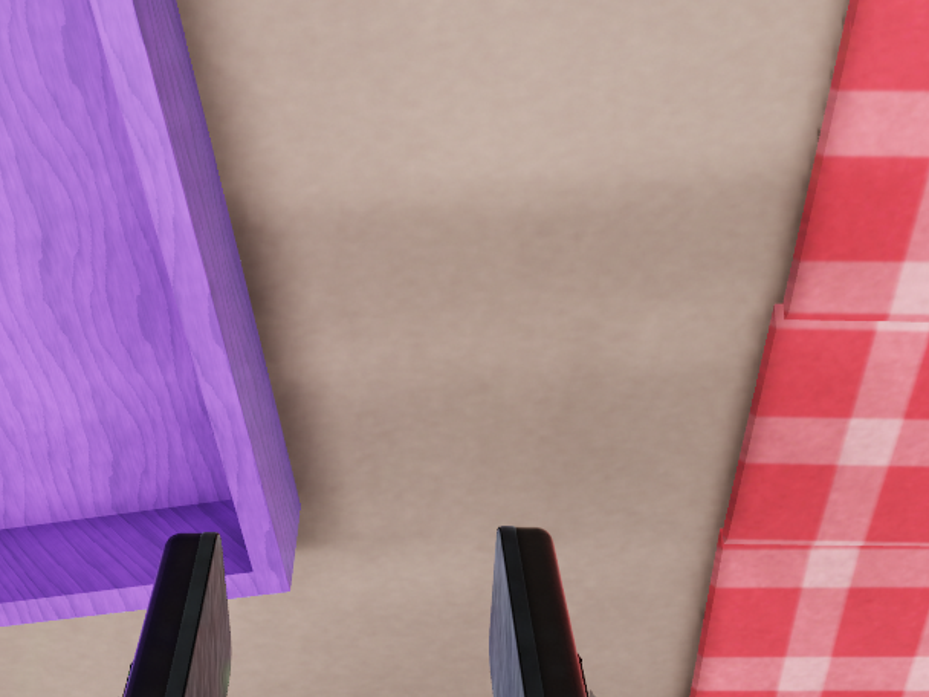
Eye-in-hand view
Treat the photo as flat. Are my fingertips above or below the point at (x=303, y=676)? above
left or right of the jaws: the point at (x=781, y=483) right
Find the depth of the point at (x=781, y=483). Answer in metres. approximately 0.311 meters
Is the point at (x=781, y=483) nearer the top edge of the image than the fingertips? yes
